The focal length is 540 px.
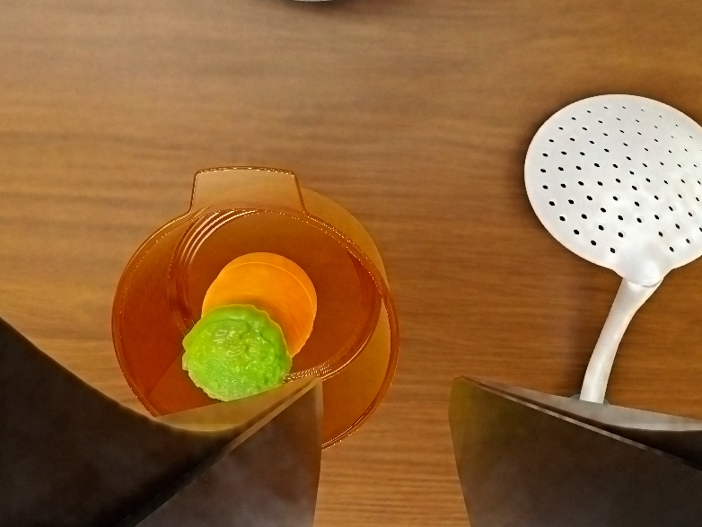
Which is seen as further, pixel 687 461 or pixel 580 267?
pixel 580 267

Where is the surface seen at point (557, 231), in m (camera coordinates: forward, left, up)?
(0.155, -0.059, 0.009)

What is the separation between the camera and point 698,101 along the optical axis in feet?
0.566

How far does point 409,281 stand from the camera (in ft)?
0.636

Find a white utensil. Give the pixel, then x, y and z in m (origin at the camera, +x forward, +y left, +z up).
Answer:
(641, 256), at (0.149, -0.080, 0.002)

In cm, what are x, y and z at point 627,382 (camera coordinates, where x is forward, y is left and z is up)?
(20.4, -10.5, -4.6)

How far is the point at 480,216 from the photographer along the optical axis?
0.186 metres

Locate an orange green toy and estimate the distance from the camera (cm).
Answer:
[268,323], 15.4 cm

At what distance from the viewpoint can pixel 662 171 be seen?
157 millimetres

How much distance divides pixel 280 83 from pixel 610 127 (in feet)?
0.336

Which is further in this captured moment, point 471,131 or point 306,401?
point 471,131

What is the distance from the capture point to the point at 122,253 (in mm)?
194

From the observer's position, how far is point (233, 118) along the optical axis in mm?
178

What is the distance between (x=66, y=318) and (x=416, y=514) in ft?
0.525

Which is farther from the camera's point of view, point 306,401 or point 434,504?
point 434,504

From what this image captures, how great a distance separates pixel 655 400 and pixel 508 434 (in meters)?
0.169

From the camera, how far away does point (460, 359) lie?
203 millimetres

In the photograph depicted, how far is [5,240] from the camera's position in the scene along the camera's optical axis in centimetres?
19.3

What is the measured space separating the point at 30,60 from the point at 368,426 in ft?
0.565
